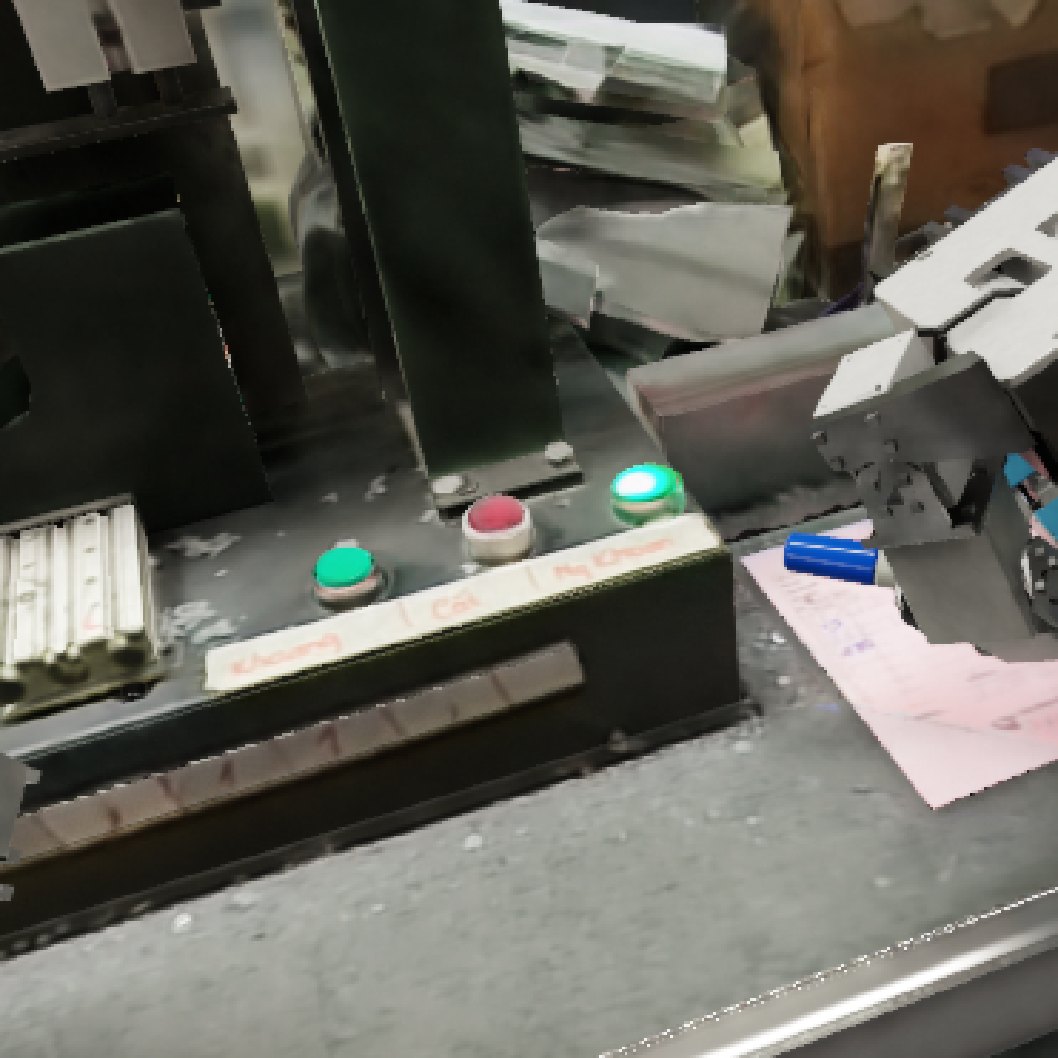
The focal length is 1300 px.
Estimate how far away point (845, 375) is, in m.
0.349
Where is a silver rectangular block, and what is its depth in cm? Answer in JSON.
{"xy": [84, 625], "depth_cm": 45.3}
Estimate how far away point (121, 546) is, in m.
0.489
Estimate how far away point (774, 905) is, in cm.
45.7
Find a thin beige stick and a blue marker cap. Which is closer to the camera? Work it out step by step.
Thin beige stick: pixel (888, 169), depth ~ 59.5 cm
Blue marker cap: pixel (845, 563), depth ~ 46.8 cm
Depths: 46.8 < 59.5
Closer: blue marker cap
